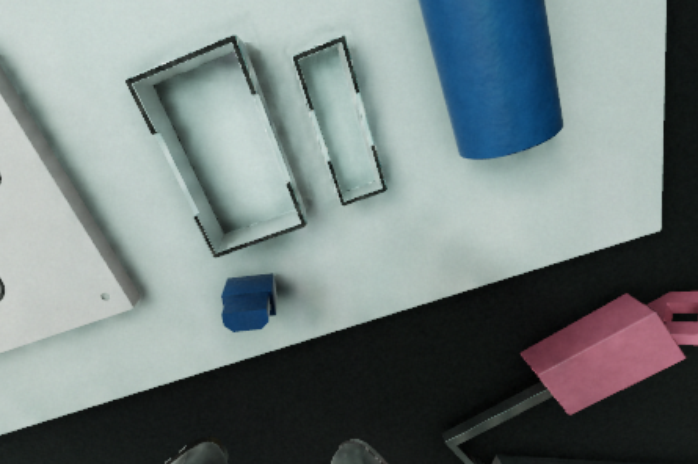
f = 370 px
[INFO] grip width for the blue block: 2.1 centimetres
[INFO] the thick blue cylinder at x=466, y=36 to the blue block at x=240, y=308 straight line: 11.6 centimetres
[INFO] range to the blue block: 14.3 centimetres
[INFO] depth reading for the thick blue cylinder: 10.6 centimetres
